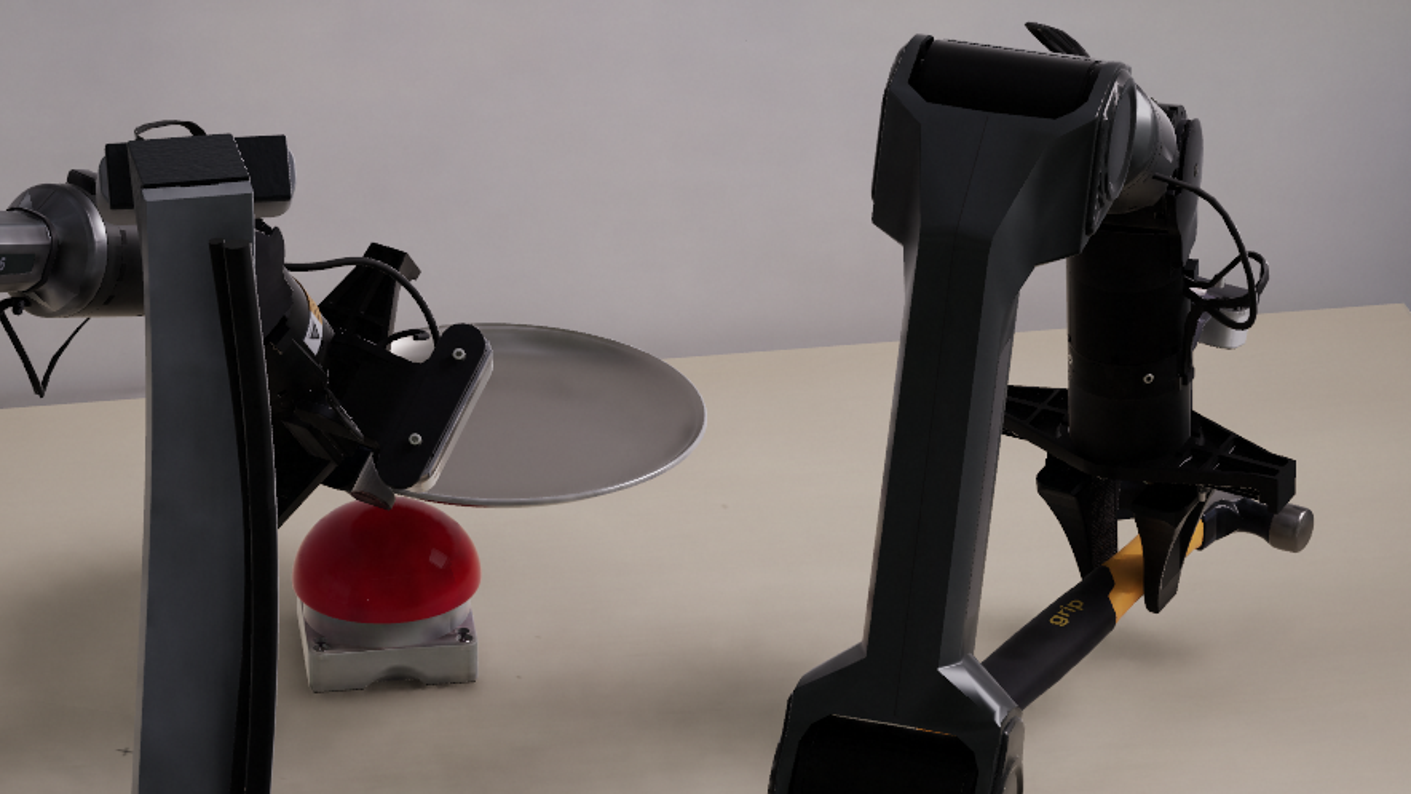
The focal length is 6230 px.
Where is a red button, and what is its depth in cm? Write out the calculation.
Pixel: (409, 582)
Opposite edges: (297, 598), (478, 586)
Apparent span = sqrt((478 - 297)**2 + (598 - 586)**2) = 181 px
Real span ~ 8.7 cm
Distance = focal length * real span / apparent span = 6230 * 8.7 / 181 = 299.5 cm
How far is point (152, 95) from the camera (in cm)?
318.6
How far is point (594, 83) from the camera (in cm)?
322.8
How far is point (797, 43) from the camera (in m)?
3.238
